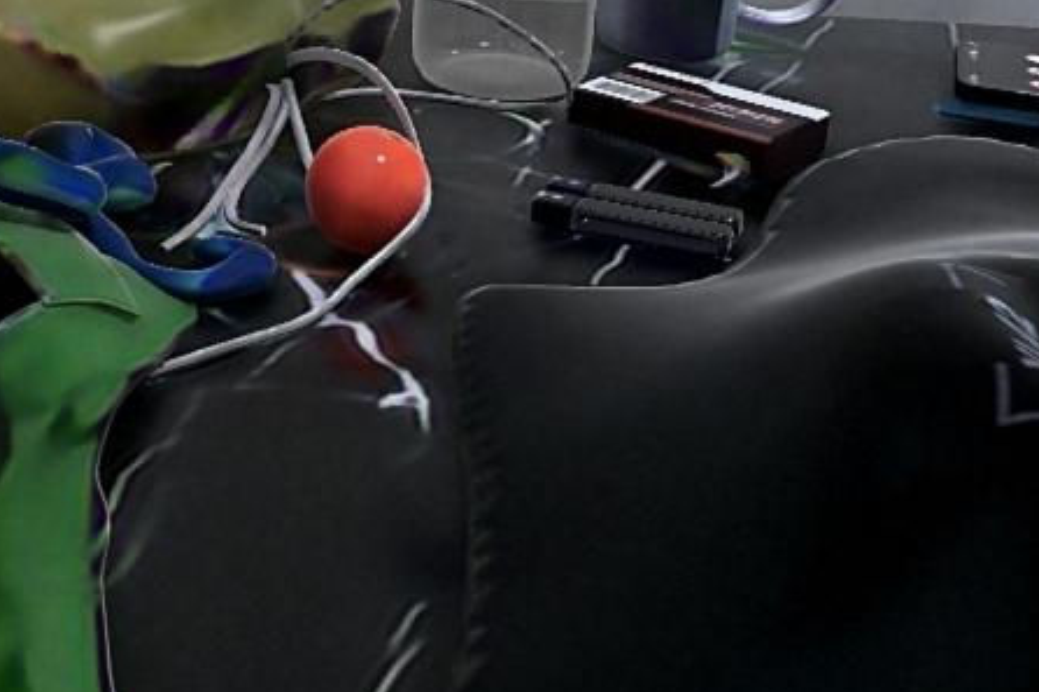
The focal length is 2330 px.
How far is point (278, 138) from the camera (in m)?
0.939
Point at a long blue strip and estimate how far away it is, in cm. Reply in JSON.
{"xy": [101, 171], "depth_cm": 82.6}
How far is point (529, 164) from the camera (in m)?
0.934
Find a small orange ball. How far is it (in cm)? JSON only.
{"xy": [371, 208], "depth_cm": 81.3}
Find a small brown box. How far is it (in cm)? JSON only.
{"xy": [772, 133], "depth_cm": 93.2}
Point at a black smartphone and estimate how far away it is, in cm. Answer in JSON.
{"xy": [1019, 71], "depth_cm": 104.9}
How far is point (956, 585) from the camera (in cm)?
53.0
